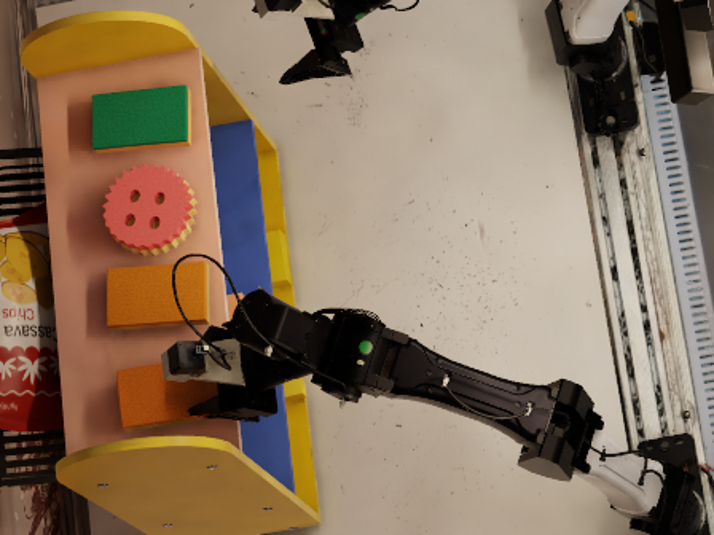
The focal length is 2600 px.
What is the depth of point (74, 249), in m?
3.002
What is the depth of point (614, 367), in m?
3.290
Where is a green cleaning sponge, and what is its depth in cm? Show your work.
Pixel: (156, 118)
Edges: (92, 123), (191, 115)
Span in the image = sqrt((191 - 92)^2 + (123 - 115)^2) = 99 px
Actual span: about 11.6 cm
Depth = focal length * actual span / span in the image = 2600 * 11.6 / 99 = 304.6 cm
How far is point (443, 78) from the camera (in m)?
3.431
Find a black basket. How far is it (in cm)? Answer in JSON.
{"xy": [45, 478], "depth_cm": 296.5}
